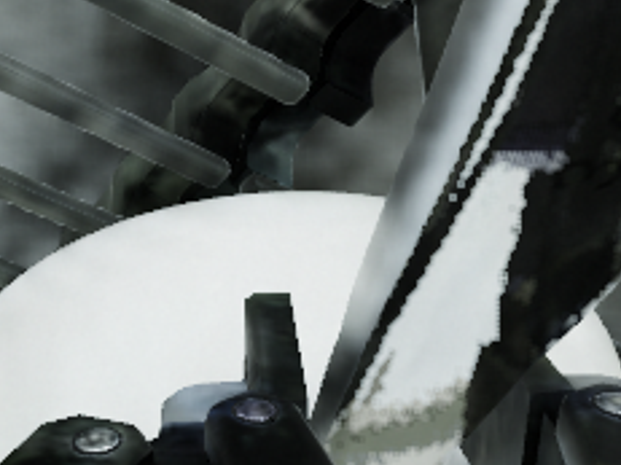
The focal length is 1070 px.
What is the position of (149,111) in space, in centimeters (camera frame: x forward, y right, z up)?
(36.0, -5.4, 4.1)

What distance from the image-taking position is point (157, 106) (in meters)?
0.358

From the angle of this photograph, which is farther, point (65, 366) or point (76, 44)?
point (76, 44)

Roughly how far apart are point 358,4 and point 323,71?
19 millimetres

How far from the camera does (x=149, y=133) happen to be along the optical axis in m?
0.283

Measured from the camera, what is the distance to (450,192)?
0.088 metres

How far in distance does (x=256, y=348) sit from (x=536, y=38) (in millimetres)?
86

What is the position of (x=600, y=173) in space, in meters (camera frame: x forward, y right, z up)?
(0.085, 0.021, 0.004)

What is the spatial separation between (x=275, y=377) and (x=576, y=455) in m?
0.039

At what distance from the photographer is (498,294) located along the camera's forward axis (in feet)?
0.341

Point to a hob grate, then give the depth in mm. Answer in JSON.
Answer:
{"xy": [280, 28], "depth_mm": 279}

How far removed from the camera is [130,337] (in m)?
0.230

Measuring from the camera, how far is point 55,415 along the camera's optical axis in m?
0.226

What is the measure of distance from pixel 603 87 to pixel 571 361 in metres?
0.187

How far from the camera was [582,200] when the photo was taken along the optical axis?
0.088 meters

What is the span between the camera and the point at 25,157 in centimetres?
36.9
